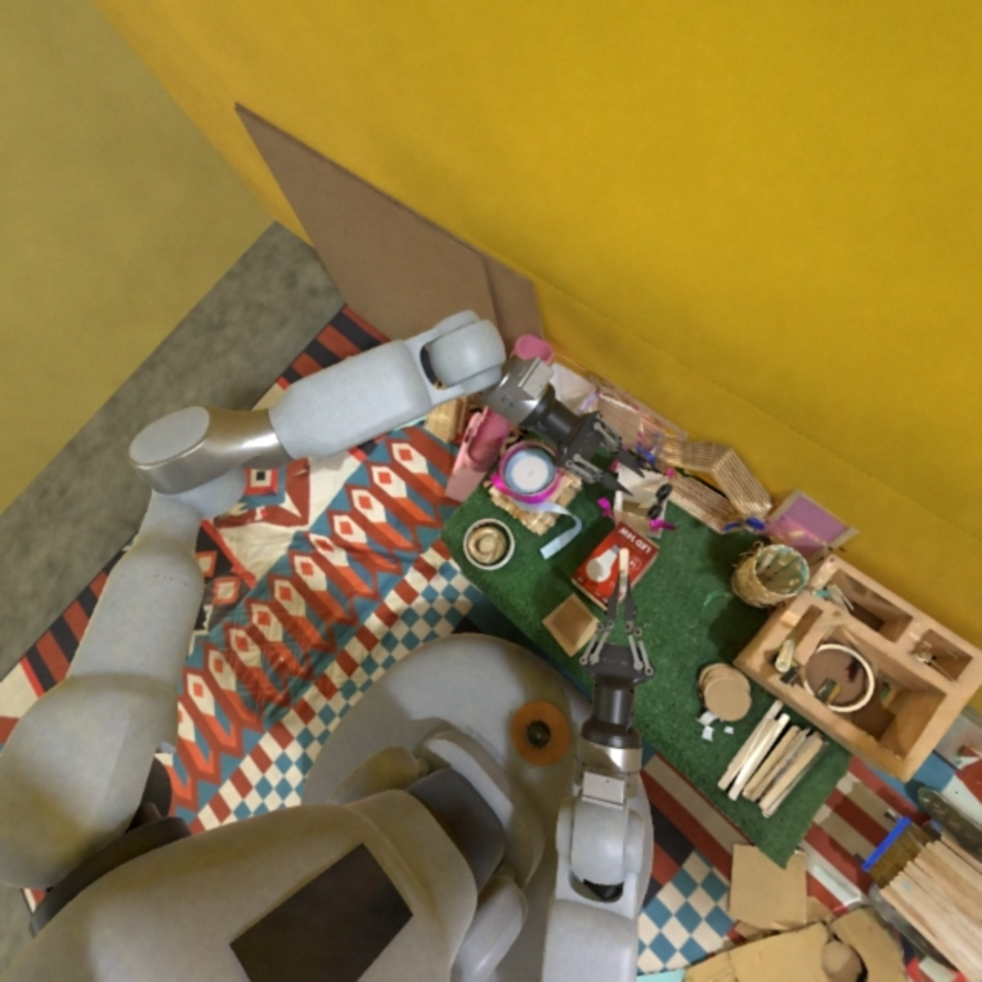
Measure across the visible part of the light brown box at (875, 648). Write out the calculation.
True size ≈ 19.7 cm
Edges: (816, 727), (909, 603)
Apparent size = √((909 - 816)² + (727 - 603)²) = 155 px
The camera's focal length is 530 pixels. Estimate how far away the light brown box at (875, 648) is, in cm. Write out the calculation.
Depth = focal length × true size / apparent size = 530 × 19.7 / 155 = 67.4 cm
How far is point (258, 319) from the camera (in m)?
1.69
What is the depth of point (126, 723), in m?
0.42
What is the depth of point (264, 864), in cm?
39.2
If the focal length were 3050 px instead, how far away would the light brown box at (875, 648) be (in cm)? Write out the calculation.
Depth = focal length × true size / apparent size = 3050 × 19.7 / 155 = 387.6 cm
